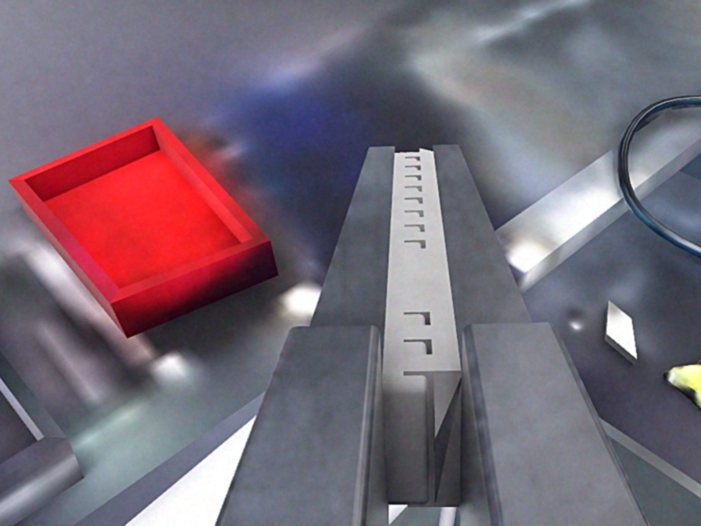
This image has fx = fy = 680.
measured depth of the flat white block at x=615, y=334 (millimetres): 396
depth at point x=203, y=248 (millimetres): 469
point x=367, y=254/point x=192, y=270 closer to camera: point x=367, y=254
farthest of point x=400, y=264 and point x=576, y=179: point x=576, y=179
camera-to-point x=573, y=269 distance (millimetres): 445
